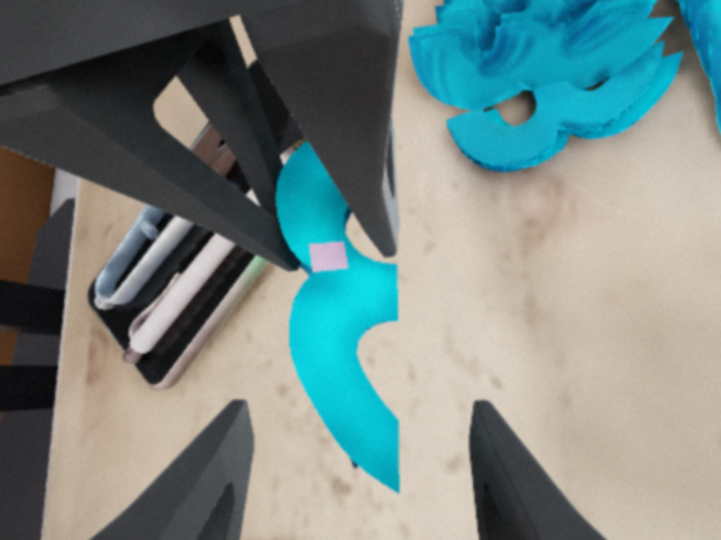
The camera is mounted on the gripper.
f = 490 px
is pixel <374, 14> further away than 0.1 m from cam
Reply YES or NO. NO.
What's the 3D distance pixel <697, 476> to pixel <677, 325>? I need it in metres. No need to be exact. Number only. 0.05
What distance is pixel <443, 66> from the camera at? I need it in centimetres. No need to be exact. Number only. 22
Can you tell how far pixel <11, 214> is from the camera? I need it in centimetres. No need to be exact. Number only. 123
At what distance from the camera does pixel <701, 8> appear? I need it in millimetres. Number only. 183
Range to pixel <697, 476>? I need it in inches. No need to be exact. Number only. 7
